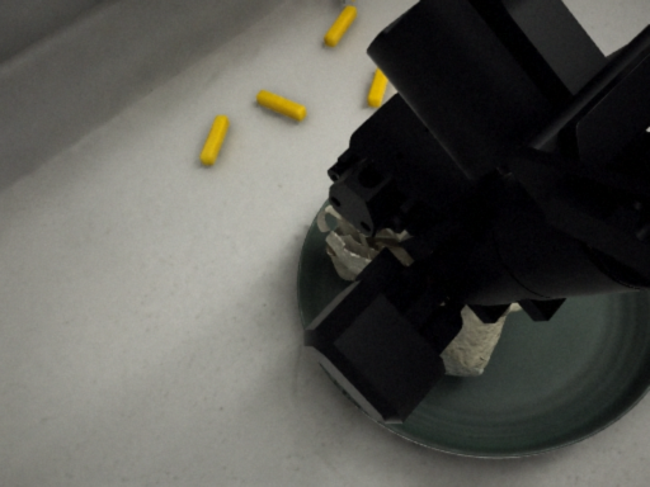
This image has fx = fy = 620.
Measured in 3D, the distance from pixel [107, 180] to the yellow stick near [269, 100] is 16.6 cm.
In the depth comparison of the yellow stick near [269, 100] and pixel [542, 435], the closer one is pixel [542, 435].
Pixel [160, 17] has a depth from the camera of 57.7 cm.
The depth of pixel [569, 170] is 16.6 cm.
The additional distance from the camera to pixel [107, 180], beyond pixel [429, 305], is 26.5 cm.
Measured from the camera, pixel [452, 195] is 27.3 cm away.
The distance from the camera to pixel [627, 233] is 15.5 cm.
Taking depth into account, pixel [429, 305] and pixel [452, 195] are 5.8 cm apart.
